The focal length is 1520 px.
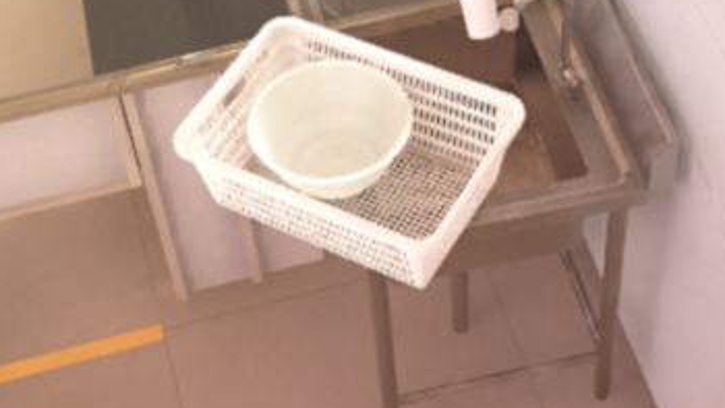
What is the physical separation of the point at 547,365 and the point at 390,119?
0.762 m

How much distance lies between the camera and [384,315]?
9.958 ft

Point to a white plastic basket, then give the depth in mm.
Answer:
(431, 255), 2665 mm

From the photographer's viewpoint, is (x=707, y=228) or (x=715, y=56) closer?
(x=715, y=56)

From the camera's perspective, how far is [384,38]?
3.206 metres

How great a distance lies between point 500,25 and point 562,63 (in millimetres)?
206

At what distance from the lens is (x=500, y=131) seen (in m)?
2.828

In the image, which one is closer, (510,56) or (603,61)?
(603,61)

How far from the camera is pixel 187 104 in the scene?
323.9cm

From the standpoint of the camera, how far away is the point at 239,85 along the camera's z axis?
3.236 m

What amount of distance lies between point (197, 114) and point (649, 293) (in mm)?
1116

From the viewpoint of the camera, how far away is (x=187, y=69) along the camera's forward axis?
3127mm

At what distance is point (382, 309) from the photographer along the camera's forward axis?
3.017 metres

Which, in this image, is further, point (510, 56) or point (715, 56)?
point (510, 56)

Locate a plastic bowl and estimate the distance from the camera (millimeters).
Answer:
[355,119], 2967 millimeters

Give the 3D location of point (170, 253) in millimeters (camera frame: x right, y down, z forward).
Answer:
(-452, 117, 3584)

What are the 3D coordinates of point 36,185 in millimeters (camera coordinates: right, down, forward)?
(-714, -41, 3313)

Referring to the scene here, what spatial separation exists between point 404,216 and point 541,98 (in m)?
0.487

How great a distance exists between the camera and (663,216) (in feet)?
10.102
